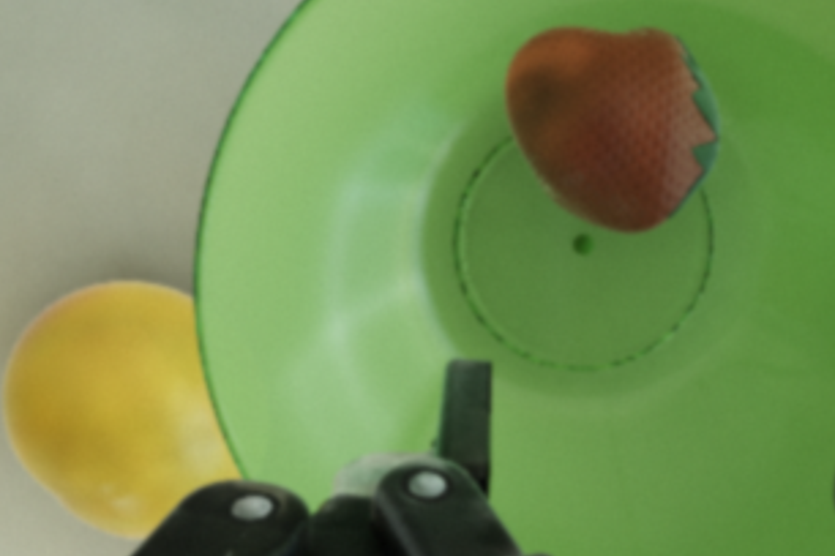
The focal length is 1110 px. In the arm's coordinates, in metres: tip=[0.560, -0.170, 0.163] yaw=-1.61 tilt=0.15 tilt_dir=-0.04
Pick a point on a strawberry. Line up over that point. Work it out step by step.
Strawberry: pixel (631, 145)
Where the gripper would land: (600, 287)
Offset right in the image ~ 0.001 m
Offset up in the image ~ 0.038 m
Image right, in the arm's axes = (cos(yaw), sin(yaw)) = (cos(-1.61), sin(-1.61)) = (-0.039, -0.999)
Image up, in the arm's axes = (-sin(yaw), cos(yaw)) = (0.999, -0.039)
Move = offset right * image right + offset up * image up = 0.001 * (-0.039, -0.999) + 0.038 * (0.999, -0.039) = (0.038, -0.002) m
Goal = tip + move = (0.560, -0.170) + (0.038, -0.002) = (0.598, -0.172) m
Distance to move = sqrt(0.038**2 + (-0.002)**2) = 0.038 m
Lined up already (within 0.02 m)? 0.038 >= 0.02, so no
